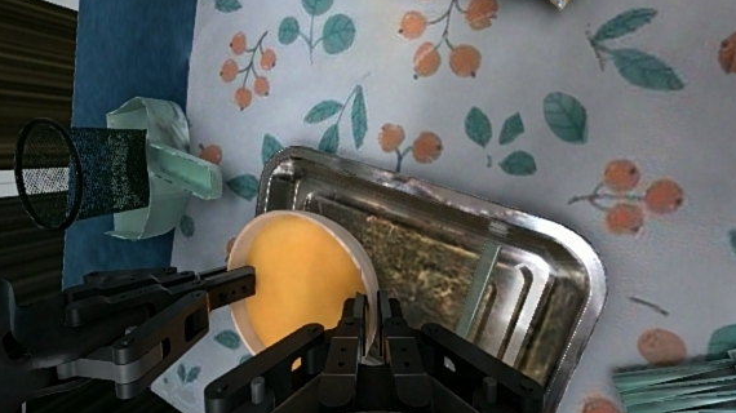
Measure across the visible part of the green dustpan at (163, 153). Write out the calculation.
Actual span ~ 13.8 cm
Opposite edges: (162, 234), (165, 100)
Apparent span = sqrt((165 - 162)**2 + (234 - 100)**2) = 134 px
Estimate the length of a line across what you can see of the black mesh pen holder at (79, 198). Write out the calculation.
Actual span ~ 7.8 cm
Opposite edges: (81, 126), (81, 219)
Apparent span = 219 - 126 = 93 px
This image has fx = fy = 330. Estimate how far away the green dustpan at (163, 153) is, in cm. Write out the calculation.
Distance from the camera = focal length * actual span / apparent span = 330 * 13.8 / 134 = 34.0 cm
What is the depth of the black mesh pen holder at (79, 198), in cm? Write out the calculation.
Distance from the camera = focal length * actual span / apparent span = 330 * 7.8 / 93 = 27.7 cm
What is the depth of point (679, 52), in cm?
18.5
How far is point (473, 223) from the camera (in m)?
0.23
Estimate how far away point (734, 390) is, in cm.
18.5
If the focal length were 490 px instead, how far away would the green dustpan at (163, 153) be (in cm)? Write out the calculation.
Distance from the camera = focal length * actual span / apparent span = 490 * 13.8 / 134 = 50.5 cm
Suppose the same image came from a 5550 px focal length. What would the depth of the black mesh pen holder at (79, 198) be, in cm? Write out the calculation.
Distance from the camera = focal length * actual span / apparent span = 5550 * 7.8 / 93 = 465.5 cm
